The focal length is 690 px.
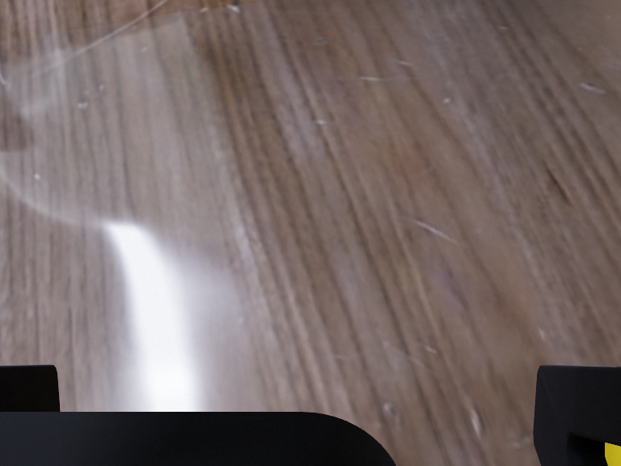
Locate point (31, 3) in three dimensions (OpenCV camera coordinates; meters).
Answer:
(-0.116, -0.095, 0.286)

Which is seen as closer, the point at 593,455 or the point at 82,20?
the point at 593,455

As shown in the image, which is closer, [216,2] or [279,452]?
[279,452]

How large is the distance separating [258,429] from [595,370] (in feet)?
0.231

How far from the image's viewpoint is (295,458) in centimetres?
3.3

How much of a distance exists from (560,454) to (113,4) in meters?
0.251

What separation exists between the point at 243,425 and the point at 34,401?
81mm

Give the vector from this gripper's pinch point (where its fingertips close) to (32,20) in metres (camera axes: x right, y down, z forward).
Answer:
(-0.111, -0.116, 0.163)

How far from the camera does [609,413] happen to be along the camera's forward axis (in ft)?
0.293

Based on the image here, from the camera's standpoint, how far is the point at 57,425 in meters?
0.037

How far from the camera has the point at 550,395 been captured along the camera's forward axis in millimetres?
109

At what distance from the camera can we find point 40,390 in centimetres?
10.9

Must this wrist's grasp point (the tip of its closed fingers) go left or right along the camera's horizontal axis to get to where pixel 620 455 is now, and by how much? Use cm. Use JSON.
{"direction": "right", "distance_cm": 7.2}

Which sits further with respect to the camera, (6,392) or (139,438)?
(6,392)

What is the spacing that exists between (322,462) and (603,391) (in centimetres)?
7.0

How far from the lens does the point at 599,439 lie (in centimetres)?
9.2

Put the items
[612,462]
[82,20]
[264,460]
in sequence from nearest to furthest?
[264,460], [612,462], [82,20]

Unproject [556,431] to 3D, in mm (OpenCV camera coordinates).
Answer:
(38, 31, 107)

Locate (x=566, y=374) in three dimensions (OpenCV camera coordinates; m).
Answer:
(0.038, 0.021, 0.103)

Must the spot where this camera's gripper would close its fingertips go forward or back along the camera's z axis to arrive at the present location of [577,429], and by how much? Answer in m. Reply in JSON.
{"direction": "back", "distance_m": 0.019}

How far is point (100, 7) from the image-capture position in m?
0.284

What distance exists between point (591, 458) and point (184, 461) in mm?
87

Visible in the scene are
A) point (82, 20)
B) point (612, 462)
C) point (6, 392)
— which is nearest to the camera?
point (6, 392)

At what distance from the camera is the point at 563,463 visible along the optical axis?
0.104 meters

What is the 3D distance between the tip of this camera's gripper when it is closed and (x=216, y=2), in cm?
21.1

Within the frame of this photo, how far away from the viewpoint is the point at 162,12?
282 millimetres
